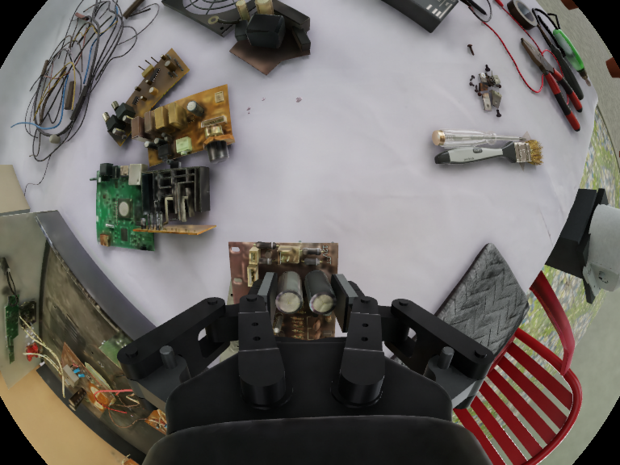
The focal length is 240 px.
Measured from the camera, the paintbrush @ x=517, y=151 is 21.0 cm away.
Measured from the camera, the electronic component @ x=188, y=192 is 20.9 cm away.
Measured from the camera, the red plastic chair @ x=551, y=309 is 33.4 cm away.
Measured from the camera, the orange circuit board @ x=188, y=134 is 21.2 cm away.
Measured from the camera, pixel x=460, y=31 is 19.5 cm away.
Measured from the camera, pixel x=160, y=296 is 24.4 cm away.
